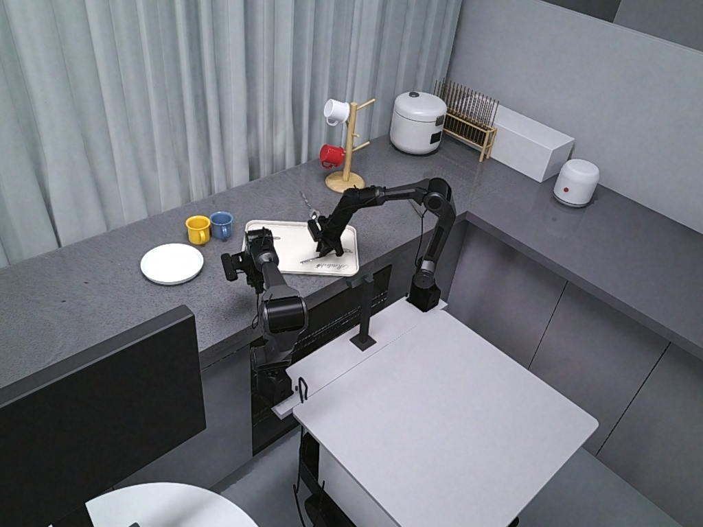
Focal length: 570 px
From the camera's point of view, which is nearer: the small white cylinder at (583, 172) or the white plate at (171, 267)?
The white plate.

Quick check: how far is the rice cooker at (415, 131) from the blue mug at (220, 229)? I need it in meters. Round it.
Roughly 1.0 metres.

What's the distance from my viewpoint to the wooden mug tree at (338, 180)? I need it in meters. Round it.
Roughly 2.2 metres.

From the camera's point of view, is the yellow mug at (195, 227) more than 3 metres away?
No.

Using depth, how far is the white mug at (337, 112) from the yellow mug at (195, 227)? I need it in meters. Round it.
Roughly 0.6 metres.

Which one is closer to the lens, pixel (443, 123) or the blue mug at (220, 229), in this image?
The blue mug at (220, 229).

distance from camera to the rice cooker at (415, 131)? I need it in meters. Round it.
Roughly 2.3 metres.

